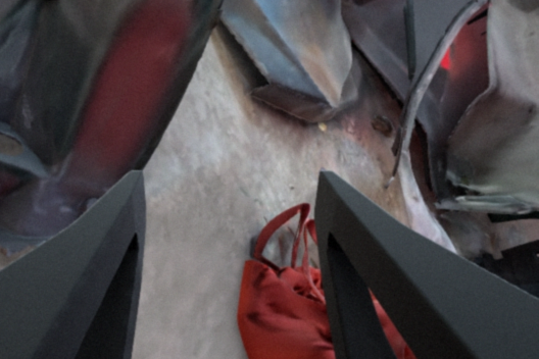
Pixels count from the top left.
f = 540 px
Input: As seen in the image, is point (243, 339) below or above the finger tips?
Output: Point (243, 339) appears below the finger tips in the image.
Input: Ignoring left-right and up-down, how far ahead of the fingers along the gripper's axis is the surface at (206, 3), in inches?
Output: 10.3 in along the approach axis.
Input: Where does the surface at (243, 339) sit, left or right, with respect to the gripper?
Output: Looks like right.
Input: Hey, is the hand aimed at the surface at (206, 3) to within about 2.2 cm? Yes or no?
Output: no
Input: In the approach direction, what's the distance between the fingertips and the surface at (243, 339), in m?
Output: About 0.223 m, forward only.
